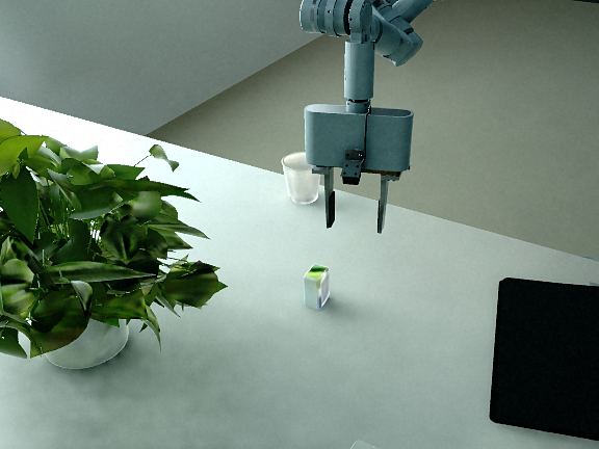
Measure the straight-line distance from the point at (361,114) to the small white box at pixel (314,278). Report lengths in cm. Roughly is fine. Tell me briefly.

That's roughly 28 centimetres.

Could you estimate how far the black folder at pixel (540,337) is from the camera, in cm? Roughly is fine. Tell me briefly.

The depth is 112 centimetres.

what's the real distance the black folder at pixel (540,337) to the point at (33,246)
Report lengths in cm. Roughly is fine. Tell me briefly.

Roughly 75 centimetres.

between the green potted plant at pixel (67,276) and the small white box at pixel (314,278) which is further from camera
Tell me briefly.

I'd go with the small white box.

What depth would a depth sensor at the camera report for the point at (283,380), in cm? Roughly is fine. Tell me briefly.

Estimated at 107 centimetres.

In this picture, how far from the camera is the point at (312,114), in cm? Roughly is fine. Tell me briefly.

The camera is 107 centimetres from the point at (312,114).

